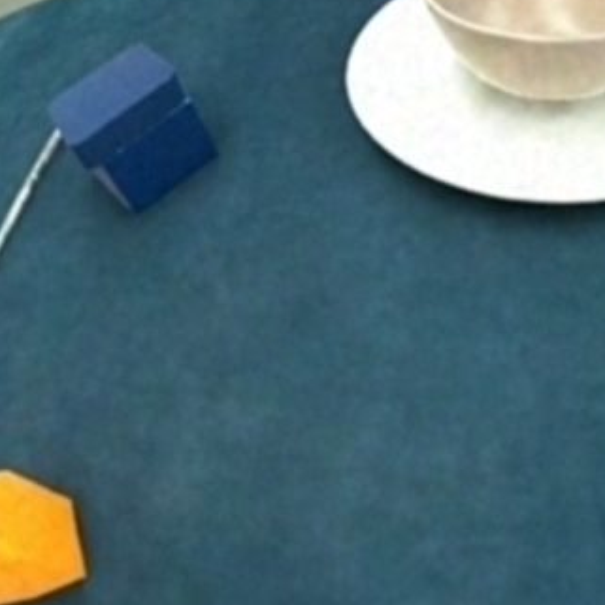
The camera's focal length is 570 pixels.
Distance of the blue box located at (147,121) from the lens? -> 9.9in.
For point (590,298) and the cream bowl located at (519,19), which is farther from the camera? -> The cream bowl located at (519,19).
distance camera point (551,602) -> 5.4in.
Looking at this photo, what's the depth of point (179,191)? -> 11.0in.
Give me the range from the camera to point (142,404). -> 8.6in.
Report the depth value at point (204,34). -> 14.6in.
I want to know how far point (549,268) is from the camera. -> 7.6in.
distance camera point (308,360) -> 8.1in.
